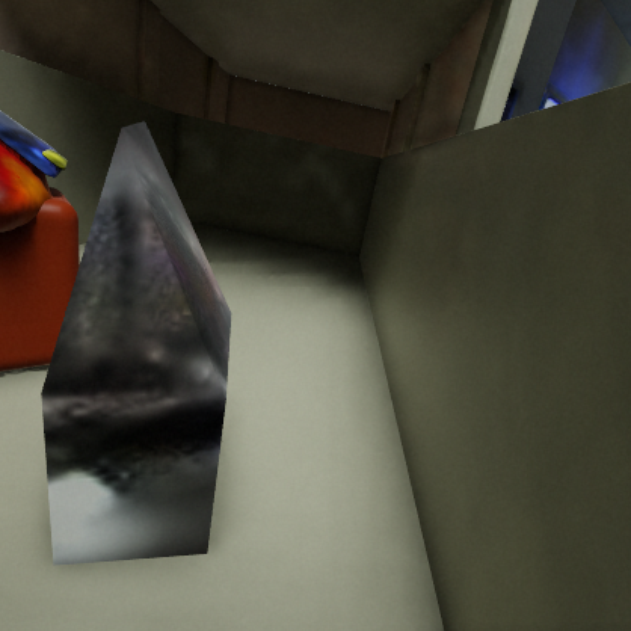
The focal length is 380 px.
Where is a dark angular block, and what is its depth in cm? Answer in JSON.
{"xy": [127, 379], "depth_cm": 9.9}
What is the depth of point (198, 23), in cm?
53.1
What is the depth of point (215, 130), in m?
0.567
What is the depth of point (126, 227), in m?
0.111
